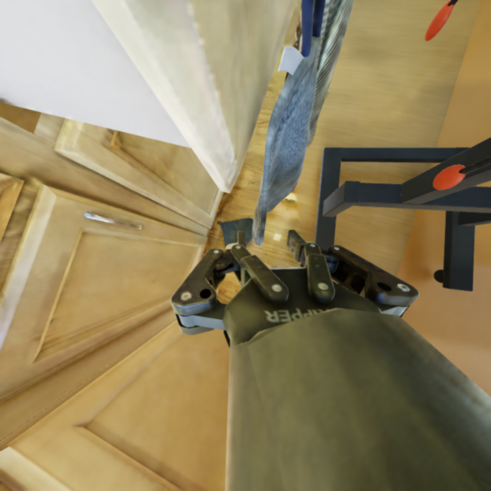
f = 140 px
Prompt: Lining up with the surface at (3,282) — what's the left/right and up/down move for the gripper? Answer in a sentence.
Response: The offset is 35.2 cm left and 6.3 cm down.

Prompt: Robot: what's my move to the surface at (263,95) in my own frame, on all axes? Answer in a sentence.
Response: Head 0.7 cm left, 12.9 cm up and 1.7 cm forward.

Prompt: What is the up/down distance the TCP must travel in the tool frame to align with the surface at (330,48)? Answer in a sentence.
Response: Jog 19.4 cm up.

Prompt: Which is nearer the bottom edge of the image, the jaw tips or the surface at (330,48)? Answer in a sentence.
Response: The jaw tips are nearer the bottom of the image than the surface at (330,48).

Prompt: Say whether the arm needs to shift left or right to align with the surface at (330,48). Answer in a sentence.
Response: Pretty sure it's right.

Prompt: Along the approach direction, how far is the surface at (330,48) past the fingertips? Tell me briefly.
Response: 9.5 cm from the fingertips.

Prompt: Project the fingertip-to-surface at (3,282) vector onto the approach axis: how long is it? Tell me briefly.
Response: 0.6 cm or so.

